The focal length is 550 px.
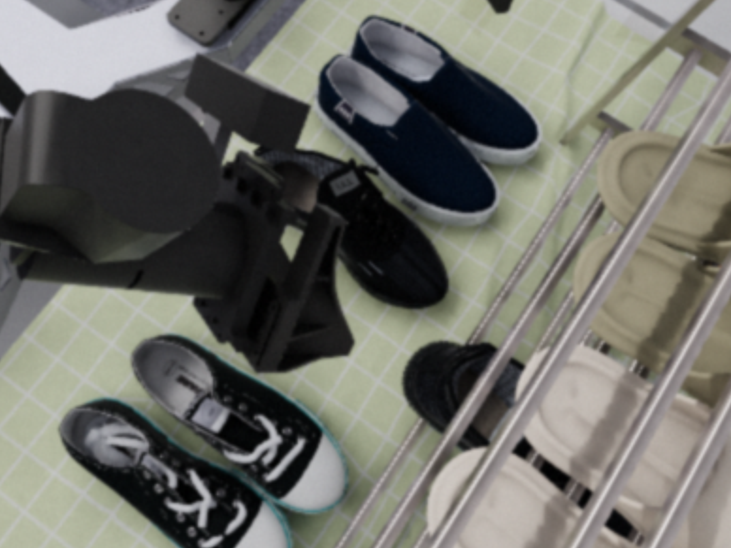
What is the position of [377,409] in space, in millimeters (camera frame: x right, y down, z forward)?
(13, 154, 630)

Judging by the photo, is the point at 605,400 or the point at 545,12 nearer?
the point at 605,400

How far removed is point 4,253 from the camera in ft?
2.12

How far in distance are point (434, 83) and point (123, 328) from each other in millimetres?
459

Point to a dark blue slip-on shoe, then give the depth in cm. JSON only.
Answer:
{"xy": [453, 189], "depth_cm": 65.1}

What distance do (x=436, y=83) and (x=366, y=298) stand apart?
26.4 centimetres

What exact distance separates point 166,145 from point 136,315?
1.538ft

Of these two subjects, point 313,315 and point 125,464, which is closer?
point 313,315

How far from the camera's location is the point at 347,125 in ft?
2.18

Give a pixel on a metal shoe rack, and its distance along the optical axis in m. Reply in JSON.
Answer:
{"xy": [633, 441], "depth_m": 0.320}

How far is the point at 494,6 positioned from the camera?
0.47 m

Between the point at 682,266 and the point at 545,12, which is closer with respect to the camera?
the point at 682,266

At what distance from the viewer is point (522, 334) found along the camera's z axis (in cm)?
44.8

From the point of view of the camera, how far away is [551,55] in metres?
0.76

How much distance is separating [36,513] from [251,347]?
436 mm

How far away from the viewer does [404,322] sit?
65.6cm

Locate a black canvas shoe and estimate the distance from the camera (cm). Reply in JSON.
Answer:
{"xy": [317, 481], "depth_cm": 55.0}

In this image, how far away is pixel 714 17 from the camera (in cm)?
80.6

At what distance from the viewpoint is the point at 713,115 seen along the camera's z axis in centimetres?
37.8

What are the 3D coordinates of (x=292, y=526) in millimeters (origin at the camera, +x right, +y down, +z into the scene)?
(-79, 272, 591)
